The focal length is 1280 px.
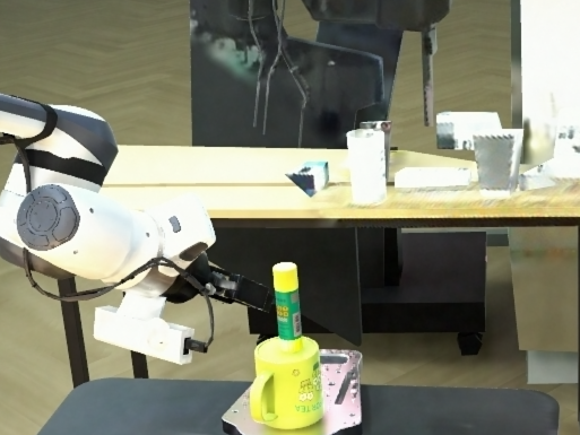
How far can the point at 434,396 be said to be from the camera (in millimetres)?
1757

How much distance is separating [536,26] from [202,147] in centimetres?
84.9

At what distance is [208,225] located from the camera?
1.386 meters

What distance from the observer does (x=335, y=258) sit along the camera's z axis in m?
3.257

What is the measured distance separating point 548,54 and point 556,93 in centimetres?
9.6

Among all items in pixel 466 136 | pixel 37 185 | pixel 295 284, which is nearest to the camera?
pixel 37 185

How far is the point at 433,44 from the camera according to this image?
3.148m

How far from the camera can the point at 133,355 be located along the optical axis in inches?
132.80

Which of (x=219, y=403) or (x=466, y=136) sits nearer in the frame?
(x=219, y=403)

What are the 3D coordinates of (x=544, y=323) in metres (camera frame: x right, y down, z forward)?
(0.627, 0.262, 3.142)

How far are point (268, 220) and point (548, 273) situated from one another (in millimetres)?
775

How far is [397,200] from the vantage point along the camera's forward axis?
2.701 meters

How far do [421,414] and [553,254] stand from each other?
145.2 centimetres

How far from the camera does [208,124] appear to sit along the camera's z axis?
318.5cm

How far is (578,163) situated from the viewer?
2.631 meters

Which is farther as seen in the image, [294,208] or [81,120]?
[294,208]

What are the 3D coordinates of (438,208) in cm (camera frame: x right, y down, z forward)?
(30.5, -1.9, 263.5)

